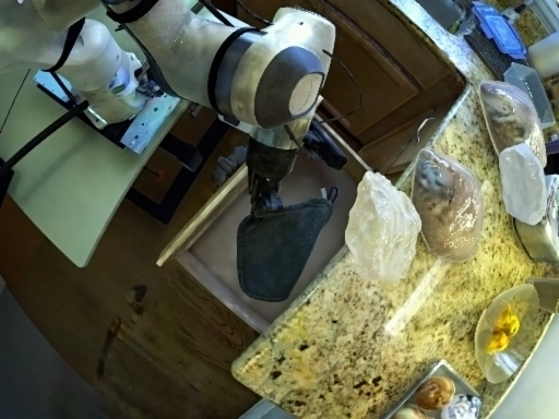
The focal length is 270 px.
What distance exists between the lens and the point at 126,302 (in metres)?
1.27

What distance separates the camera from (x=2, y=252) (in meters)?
1.14

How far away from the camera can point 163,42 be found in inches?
8.20

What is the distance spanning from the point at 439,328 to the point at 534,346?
1.238 ft

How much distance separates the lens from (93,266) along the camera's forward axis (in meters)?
1.25

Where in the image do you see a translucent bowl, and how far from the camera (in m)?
(518,299), 0.504 m

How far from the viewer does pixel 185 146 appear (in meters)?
1.04

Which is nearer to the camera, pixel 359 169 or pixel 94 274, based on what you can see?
pixel 359 169

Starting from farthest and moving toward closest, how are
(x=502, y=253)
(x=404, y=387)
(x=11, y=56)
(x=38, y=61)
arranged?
(x=502, y=253) > (x=404, y=387) > (x=38, y=61) > (x=11, y=56)

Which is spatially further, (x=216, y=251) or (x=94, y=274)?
(x=94, y=274)

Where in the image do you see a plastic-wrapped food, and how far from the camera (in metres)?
[447,223], 0.440 metres

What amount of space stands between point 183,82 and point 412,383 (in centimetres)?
72.9

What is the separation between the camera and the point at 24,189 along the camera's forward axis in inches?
19.94

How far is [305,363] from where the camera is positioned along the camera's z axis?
0.47m

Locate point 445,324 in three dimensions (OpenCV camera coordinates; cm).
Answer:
(39.0, 27.0, 51.7)

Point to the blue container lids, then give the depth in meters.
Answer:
(508, 40), 0.551 meters

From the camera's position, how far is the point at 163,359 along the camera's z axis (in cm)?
128.3

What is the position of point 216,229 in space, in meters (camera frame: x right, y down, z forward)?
(-0.147, 0.047, 0.626)

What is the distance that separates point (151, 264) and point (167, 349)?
494mm

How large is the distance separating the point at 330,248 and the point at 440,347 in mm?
379
